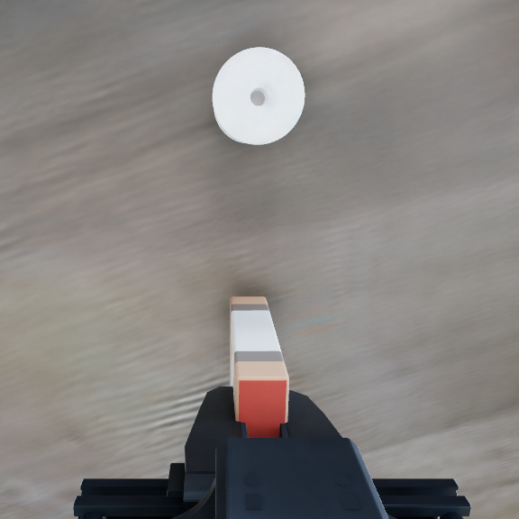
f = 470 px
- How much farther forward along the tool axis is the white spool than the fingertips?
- 14 millimetres
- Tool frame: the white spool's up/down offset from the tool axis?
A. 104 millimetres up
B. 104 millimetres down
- A
